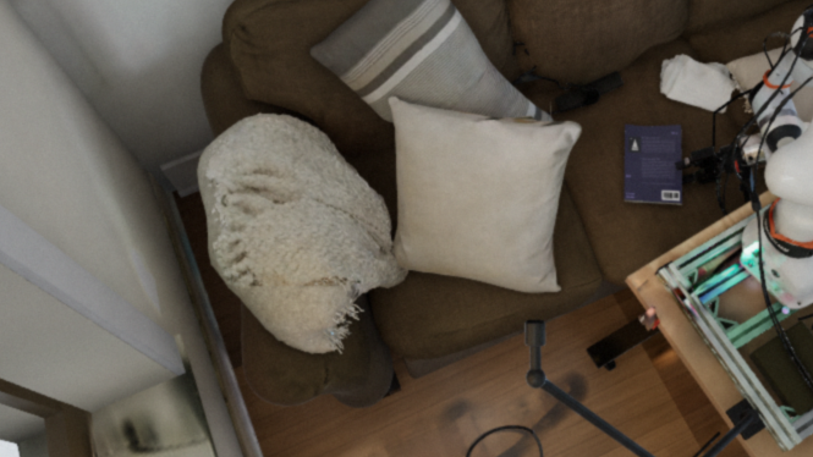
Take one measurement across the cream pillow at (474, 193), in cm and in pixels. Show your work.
Physical size: about 39.6 cm
Opposite edges: (463, 277), (485, 116)
Size in the image = sqrt((485 - 463)^2 + (277 - 116)^2) = 162 px
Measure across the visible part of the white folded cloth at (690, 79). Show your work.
Physical size: about 20.8 cm
Opposite edges: (661, 71), (732, 92)
Size in the image = sqrt((732 - 661)^2 + (92 - 71)^2) = 74 px
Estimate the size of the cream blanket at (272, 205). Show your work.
Physical size: about 48.9 cm
Opposite edges: (213, 140), (356, 299)
Size in the image = sqrt((356 - 213)^2 + (299 - 140)^2) = 214 px
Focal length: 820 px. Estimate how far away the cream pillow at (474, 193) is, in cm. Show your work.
Depth = focal length * physical size / size in the image = 820 * 39.6 / 162 = 200.4 cm
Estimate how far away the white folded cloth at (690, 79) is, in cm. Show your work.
Depth = focal length * physical size / size in the image = 820 * 20.8 / 74 = 230.5 cm
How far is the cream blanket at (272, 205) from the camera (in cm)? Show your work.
Depth = focal length * physical size / size in the image = 820 * 48.9 / 214 = 187.4 cm
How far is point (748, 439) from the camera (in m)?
1.720
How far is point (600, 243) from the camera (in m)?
2.156
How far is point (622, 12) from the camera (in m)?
2.187
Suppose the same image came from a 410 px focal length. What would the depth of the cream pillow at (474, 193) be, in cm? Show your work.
Depth = focal length * physical size / size in the image = 410 * 39.6 / 162 = 100.2 cm
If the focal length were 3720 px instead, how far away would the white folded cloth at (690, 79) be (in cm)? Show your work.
Depth = focal length * physical size / size in the image = 3720 * 20.8 / 74 = 1045.6 cm
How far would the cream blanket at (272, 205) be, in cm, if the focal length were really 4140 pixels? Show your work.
Depth = focal length * physical size / size in the image = 4140 * 48.9 / 214 = 946.0 cm
